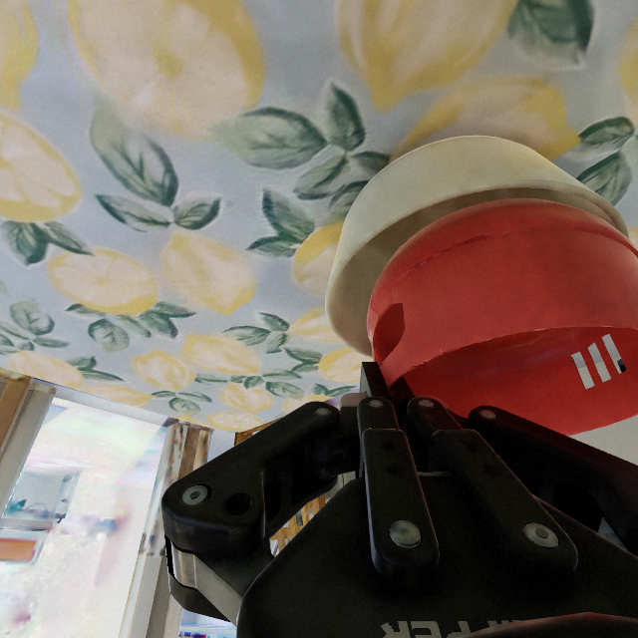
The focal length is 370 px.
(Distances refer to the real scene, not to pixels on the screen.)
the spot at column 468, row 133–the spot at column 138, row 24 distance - 0.156 metres
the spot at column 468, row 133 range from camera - 0.188 metres
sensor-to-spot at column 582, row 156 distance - 0.198 metres
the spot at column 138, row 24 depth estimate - 0.150 metres
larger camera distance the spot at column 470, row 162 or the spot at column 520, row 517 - The spot at column 470, row 162
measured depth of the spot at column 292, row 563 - 0.069 metres
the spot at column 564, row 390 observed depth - 0.198 metres
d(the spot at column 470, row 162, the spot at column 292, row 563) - 0.155 metres
